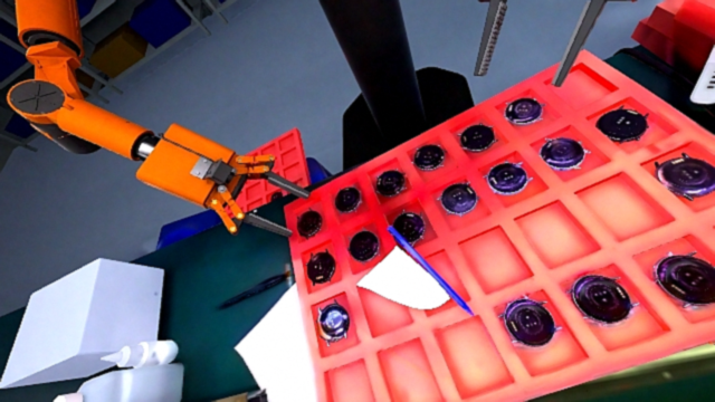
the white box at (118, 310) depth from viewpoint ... 0.41 m
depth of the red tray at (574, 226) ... 0.29 m
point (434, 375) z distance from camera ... 0.28 m
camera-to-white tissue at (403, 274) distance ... 0.31 m
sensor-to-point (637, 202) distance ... 0.28 m
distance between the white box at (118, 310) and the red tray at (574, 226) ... 0.64 m
